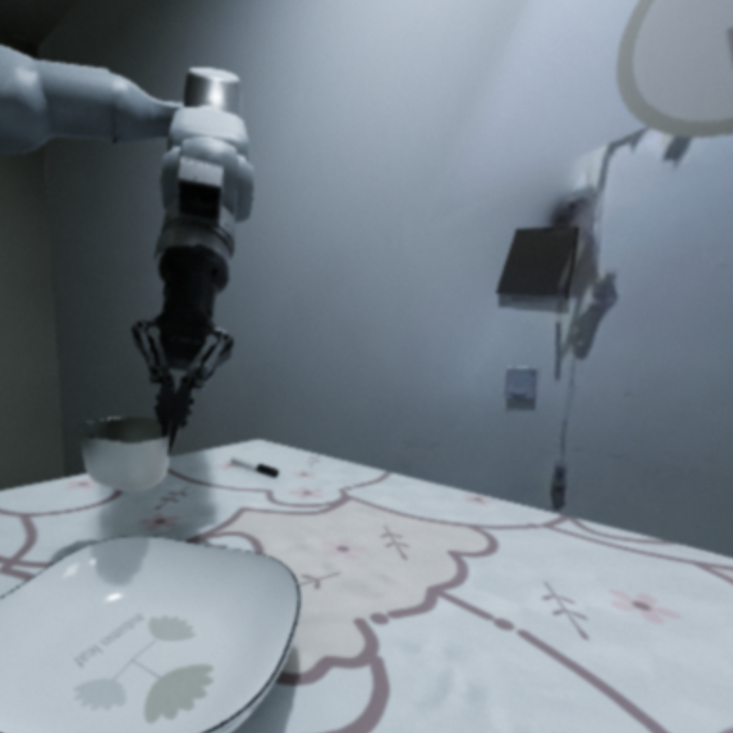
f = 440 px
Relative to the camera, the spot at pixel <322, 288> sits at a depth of 111.5 cm.
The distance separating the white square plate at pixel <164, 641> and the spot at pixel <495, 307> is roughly 80.2 cm.
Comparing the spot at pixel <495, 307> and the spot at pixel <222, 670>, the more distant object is the spot at pixel <495, 307>.
